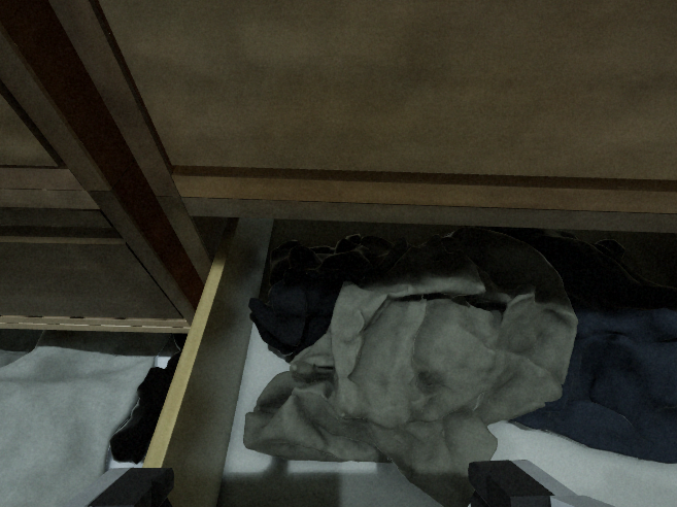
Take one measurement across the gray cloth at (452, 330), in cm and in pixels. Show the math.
Actual span ≈ 27.4 cm
Endpoints: (366, 461), (513, 238)
Span in the image = √((513 - 366)² + (461 - 238)²) = 267 px
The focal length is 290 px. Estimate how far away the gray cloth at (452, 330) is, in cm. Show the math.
Depth = focal length × actual span / span in the image = 290 × 27.4 / 267 = 29.8 cm
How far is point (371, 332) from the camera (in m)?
0.27
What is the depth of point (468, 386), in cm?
25.9
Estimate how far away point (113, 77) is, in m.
0.16
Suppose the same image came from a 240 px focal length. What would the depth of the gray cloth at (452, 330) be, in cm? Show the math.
Depth = focal length × actual span / span in the image = 240 × 27.4 / 267 = 24.6 cm
